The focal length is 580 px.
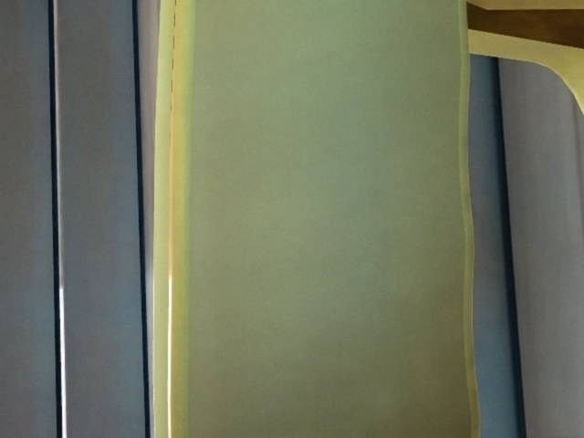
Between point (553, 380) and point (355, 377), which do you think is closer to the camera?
point (355, 377)

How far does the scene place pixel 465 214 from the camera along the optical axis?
6.8cm

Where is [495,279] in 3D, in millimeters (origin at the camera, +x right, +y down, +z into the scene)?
(225, 67, 647)

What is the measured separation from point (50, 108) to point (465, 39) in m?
1.42

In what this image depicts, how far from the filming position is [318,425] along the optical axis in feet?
0.21

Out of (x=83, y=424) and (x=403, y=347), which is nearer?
(x=403, y=347)

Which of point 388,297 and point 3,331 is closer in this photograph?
point 388,297

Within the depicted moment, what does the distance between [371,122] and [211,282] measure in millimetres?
25

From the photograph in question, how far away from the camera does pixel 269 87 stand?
0.209 ft

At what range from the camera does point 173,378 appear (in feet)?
0.20

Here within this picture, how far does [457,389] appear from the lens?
67 millimetres

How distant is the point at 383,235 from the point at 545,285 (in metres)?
0.61

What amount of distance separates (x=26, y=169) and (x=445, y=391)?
4.529ft

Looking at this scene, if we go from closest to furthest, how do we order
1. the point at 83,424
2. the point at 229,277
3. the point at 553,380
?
the point at 229,277 → the point at 553,380 → the point at 83,424

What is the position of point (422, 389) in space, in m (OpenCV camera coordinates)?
(0.015, 0.019, 0.066)

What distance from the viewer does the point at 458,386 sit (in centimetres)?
6.7

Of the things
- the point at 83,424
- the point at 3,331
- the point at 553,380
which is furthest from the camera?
the point at 3,331

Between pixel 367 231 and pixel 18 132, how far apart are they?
139.3 cm

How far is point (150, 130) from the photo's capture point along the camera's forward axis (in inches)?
40.66

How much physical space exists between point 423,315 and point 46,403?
4.547ft

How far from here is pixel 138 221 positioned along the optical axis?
1.09 m

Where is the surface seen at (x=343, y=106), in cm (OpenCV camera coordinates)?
(0.6, -1.3, 6.5)

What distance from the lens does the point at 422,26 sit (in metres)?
0.07
